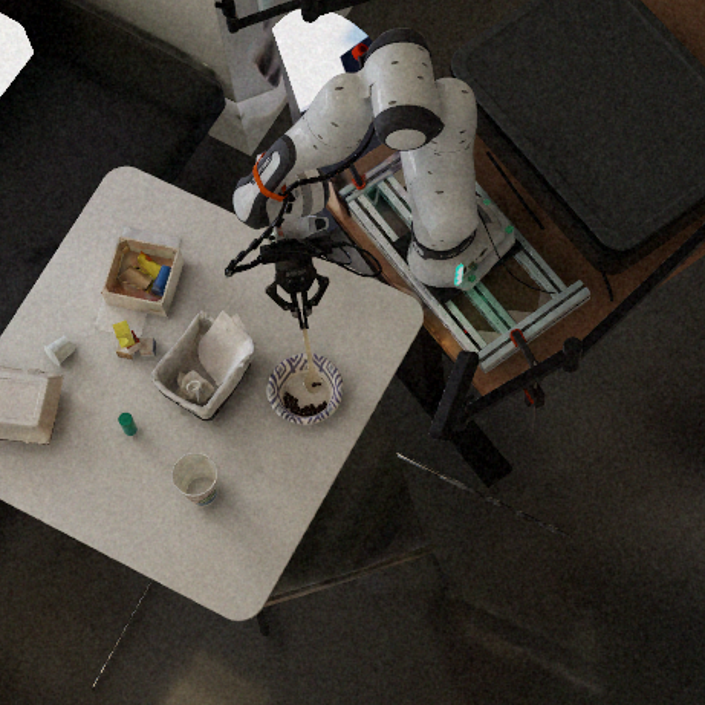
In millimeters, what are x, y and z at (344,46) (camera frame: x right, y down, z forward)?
(-17, -681, 4016)

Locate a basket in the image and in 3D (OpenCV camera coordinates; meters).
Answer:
(184, 357), at (-0.340, 0.009, 3.645)

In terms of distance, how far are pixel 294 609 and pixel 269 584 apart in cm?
74.6

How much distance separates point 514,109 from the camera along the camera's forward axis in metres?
3.62

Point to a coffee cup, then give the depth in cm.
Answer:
(201, 487), 355.7 cm

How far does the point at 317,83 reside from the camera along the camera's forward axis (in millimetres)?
3984

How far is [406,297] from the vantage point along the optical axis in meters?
3.70

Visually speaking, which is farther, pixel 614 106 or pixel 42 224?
pixel 42 224

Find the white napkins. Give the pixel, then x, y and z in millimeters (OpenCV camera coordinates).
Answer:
[217,361], at (-270, 18, 3620)

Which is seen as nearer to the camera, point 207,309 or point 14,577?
point 207,309

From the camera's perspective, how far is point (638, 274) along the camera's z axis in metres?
3.70

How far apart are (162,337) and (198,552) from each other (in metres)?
0.47

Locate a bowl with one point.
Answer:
(286, 378)

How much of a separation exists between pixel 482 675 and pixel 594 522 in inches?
17.71

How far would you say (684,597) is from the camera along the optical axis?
13.655ft

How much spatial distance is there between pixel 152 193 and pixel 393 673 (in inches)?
48.64

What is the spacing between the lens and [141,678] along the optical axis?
4174mm

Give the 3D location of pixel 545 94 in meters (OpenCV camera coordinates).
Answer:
(0.388, -0.520, 3.628)

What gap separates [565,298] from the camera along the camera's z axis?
366.4cm

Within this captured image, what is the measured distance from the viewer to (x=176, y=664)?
4180mm
